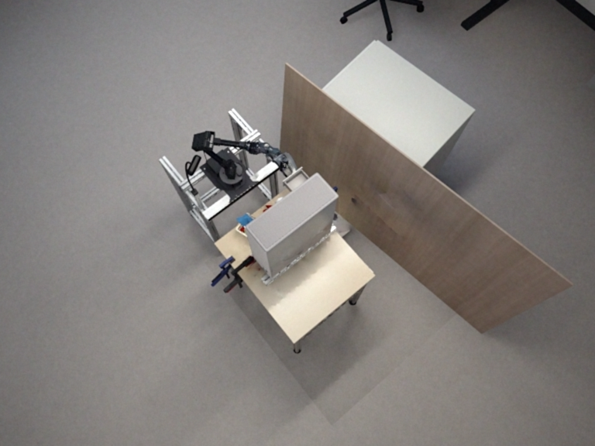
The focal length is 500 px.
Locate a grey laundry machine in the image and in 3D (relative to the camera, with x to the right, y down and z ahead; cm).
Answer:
(290, 240), at (-2.9, 7.0, 201.6)

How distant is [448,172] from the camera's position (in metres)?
3.350

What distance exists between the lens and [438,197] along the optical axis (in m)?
2.360

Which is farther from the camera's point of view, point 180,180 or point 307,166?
point 307,166

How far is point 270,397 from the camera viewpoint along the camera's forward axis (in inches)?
112.86

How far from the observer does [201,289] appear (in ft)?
10.107

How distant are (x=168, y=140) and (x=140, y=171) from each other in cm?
28.6

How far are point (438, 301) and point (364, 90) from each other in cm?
136.2

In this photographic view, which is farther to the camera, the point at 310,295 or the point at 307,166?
the point at 307,166

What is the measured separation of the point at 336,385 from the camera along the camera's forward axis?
2.889m

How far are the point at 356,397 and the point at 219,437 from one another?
798mm

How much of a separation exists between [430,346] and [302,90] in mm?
1641

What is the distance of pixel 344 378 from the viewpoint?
290.2 centimetres

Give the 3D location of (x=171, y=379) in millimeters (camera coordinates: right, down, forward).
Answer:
(-726, 900, 2902)

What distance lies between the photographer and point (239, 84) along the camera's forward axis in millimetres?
3589

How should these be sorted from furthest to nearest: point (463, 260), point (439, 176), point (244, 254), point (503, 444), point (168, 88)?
point (168, 88)
point (439, 176)
point (503, 444)
point (463, 260)
point (244, 254)

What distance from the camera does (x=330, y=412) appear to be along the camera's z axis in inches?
111.76

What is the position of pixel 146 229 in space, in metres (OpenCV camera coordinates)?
(-0.963, 0.042, 3.216)
